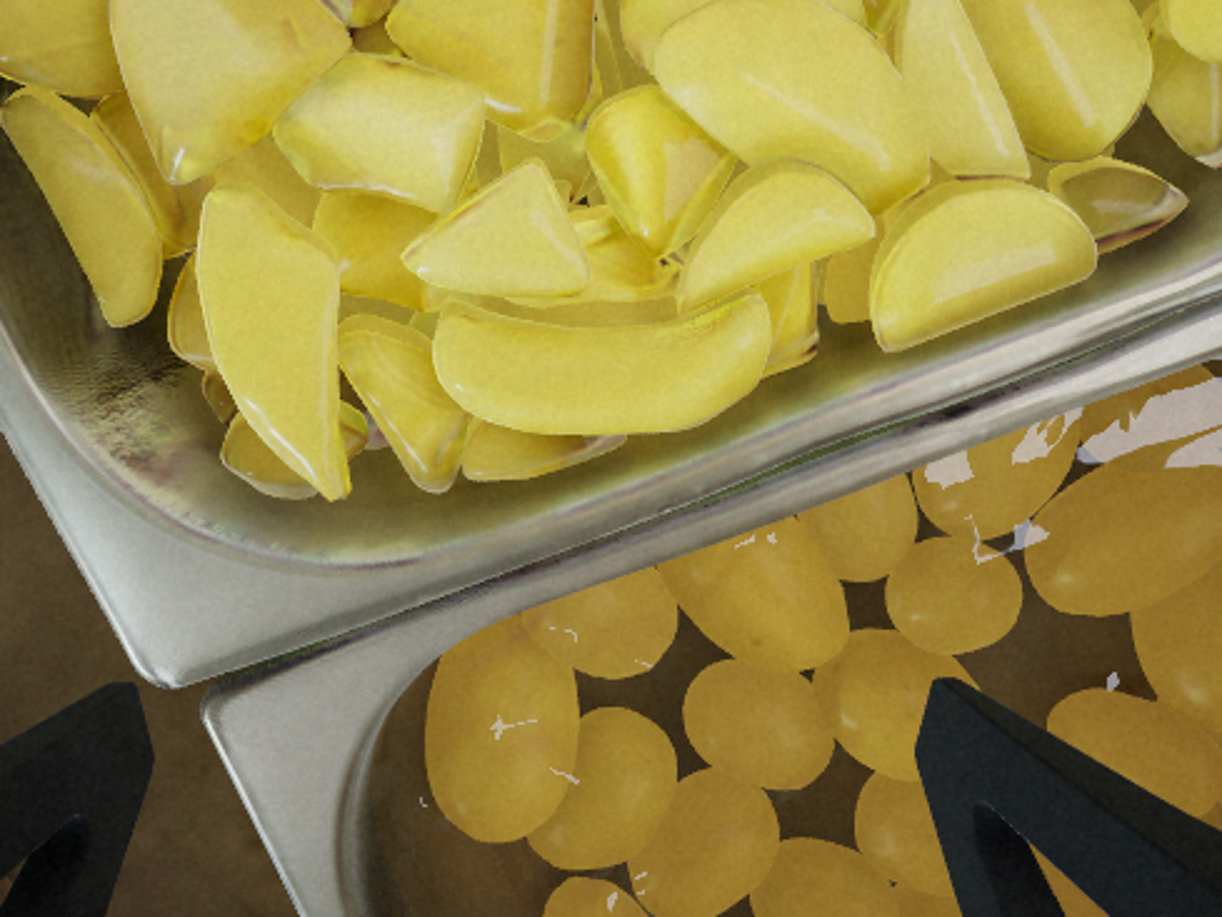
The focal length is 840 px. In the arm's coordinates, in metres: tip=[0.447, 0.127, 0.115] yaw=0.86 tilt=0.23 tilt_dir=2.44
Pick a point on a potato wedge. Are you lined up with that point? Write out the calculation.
Potato wedge: at (583, 363)
Spot straight below the gripper: (545, 515)
Offset right in the picture ≈ 0.008 m
Offset up in the picture ≈ 0.033 m
Picture right, in the arm's axes = (cos(yaw), sin(yaw)) = (cos(0.86), sin(0.86)) = (0.652, 0.758)
Picture up, in the arm's axes = (-sin(yaw), cos(yaw)) = (-0.758, 0.652)
Move = offset right × picture right + offset up × picture up = 0.008 × (0.652, 0.758) + 0.033 × (-0.758, 0.652) = (-0.020, 0.028) m
New position = tip + move = (0.447, 0.127) + (-0.020, 0.028) = (0.427, 0.155) m
Length of the move = √((-0.020)² + 0.028²) = 0.034 m
Lined up (within 0.02 m)? 0.034 ≥ 0.02, so no
